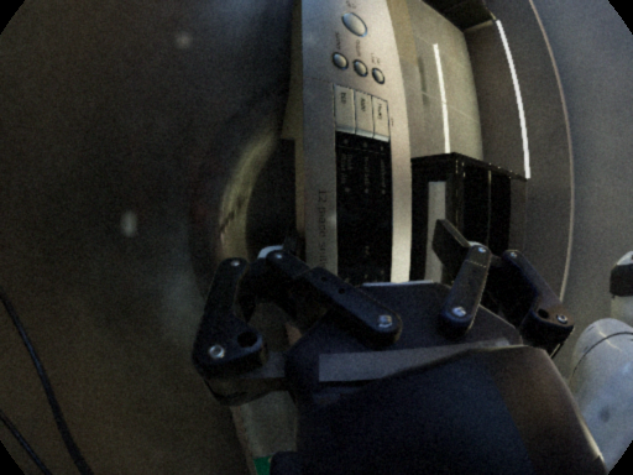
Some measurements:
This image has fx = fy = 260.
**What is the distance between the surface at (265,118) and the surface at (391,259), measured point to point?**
0.119 m or so.

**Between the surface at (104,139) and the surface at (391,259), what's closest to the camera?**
It looks like the surface at (104,139) is nearer.

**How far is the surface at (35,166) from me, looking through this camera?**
It's 0.080 m away.

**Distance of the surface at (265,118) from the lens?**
The depth is 0.136 m.

